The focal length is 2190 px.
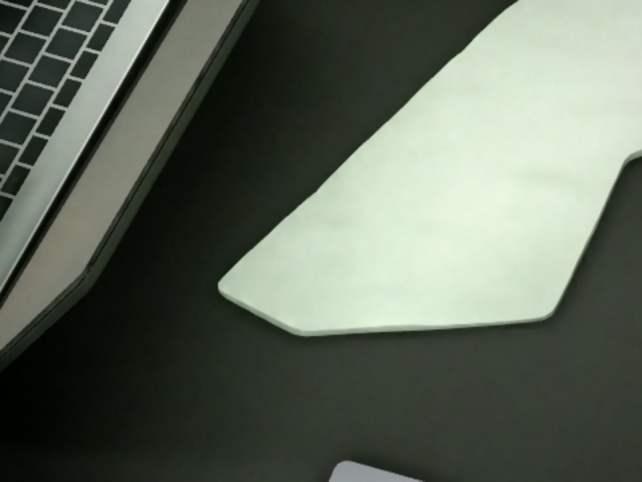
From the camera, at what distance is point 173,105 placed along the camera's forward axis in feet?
2.822

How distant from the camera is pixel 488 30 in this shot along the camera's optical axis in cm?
105.5

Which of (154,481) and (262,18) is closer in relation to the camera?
(154,481)

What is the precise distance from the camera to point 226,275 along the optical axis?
989mm

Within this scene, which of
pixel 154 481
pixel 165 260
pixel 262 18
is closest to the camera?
pixel 154 481

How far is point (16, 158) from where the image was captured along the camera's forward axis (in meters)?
1.032

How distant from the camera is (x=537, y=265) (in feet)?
3.205

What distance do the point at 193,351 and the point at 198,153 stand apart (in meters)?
0.110

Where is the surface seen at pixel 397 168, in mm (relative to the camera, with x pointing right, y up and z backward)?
(36, 34, -1014)

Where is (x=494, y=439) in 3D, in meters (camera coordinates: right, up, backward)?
(0.074, -0.085, -0.937)

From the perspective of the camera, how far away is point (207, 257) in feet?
3.290

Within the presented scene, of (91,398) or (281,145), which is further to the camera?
(281,145)

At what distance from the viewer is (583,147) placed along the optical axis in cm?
101.1

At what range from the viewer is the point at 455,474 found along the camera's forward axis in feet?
3.048

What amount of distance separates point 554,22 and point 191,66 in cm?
23.9

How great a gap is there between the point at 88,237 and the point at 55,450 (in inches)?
5.75

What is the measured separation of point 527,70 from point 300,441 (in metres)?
0.220

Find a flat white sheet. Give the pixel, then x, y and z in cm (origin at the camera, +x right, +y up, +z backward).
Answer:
(432,232), at (5.1, 0.4, -99.2)
